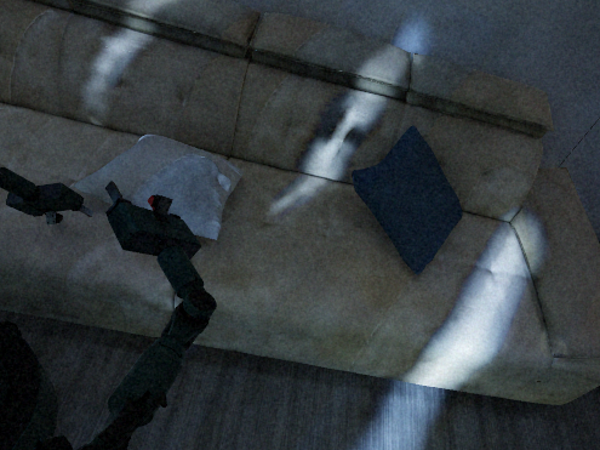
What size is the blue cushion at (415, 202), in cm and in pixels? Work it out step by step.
True size ≈ 36.6 cm
Opposite edges: (384, 157), (443, 242)
Size in pixels = √((443 - 384)² + (242 - 157)²) = 103 px
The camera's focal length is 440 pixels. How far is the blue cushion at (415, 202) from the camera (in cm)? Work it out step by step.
Distance = focal length · true size / size in pixels = 440 · 36.6 / 103 = 156.3 cm
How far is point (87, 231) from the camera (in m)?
1.298
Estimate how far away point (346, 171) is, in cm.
174.6
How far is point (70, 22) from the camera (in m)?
1.510
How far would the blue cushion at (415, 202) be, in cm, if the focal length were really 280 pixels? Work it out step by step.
Distance = focal length · true size / size in pixels = 280 · 36.6 / 103 = 99.5 cm
